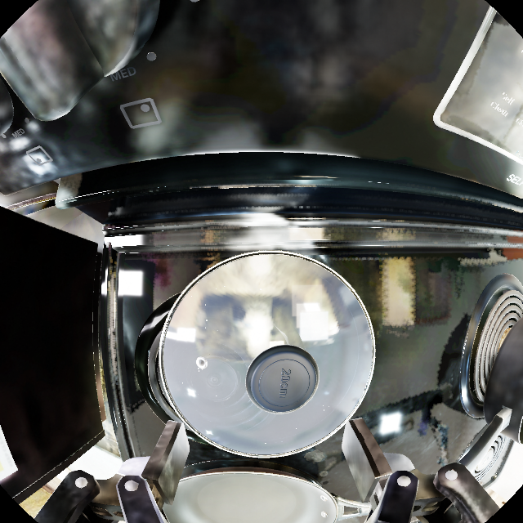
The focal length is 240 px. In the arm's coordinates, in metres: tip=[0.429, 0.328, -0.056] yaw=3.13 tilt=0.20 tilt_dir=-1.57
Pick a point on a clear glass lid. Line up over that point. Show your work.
Clear glass lid: at (272, 351)
Spot straight below the gripper: (266, 396)
Gap right in the picture: about 0.004 m
Gap up in the picture: about 0.031 m
Picture right, in the arm's axes = (cos(yaw), sin(yaw)) = (cos(3.13), sin(3.13)) = (-1.000, 0.012)
Picture up, in the arm's axes = (-sin(yaw), cos(yaw)) = (-0.012, -1.000)
Move = gap right * picture right + gap up * picture up = 0.004 * (-1.000, 0.012) + 0.031 * (-0.012, -1.000) = (-0.004, -0.031) m
Goal = tip + move = (0.429, 0.328) + (-0.004, -0.031) = (0.425, 0.297) m
Distance to move = sqrt((-0.004)^2 + (-0.031)^2) = 0.031 m
Lined up already (within 0.02 m)? 0.031 >= 0.02, so no
